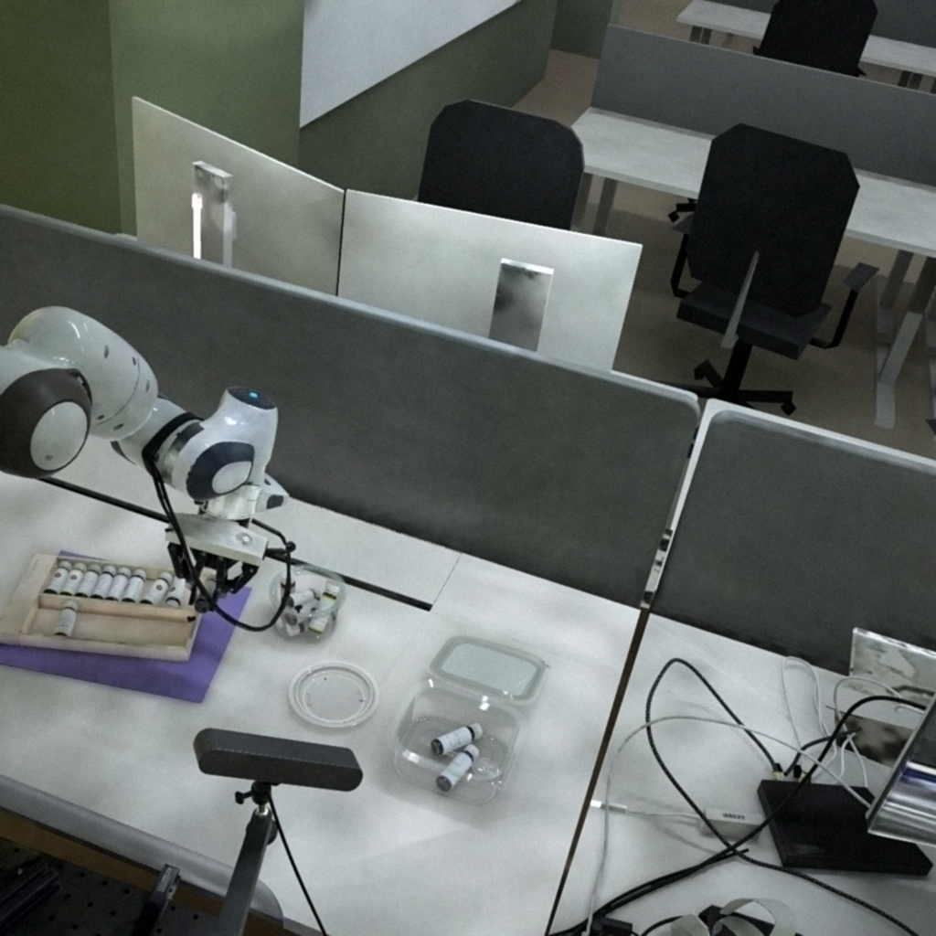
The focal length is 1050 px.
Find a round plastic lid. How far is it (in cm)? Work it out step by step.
Position in the image: (335, 702)
Opposite edges: (288, 694), (379, 694)
Size in the image = 379 - 288 = 91 px
True size ≈ 13.4 cm
Depth = focal length × true size / size in the image = 1050 × 13.4 / 91 = 154.6 cm
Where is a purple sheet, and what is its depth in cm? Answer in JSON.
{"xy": [185, 679], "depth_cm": 156.7}
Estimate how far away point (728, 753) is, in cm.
159.8
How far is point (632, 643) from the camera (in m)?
2.828
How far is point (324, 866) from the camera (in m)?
1.347
